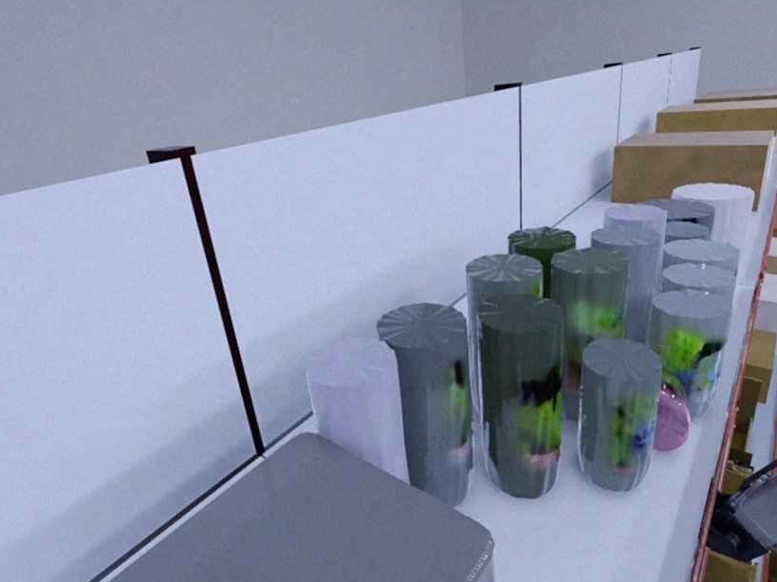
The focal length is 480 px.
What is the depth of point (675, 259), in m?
0.78
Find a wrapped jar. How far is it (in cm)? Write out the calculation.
Position in the image: (606, 374)
Endpoints: (615, 490), (623, 339)
Size in pixels = √((623 - 615)² + (490 - 339)²) = 151 px
True size ≈ 17.6 cm
Depth = focal length × true size / size in pixels = 480 × 17.6 / 151 = 55.9 cm
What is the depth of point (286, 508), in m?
0.39
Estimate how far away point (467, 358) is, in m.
0.52
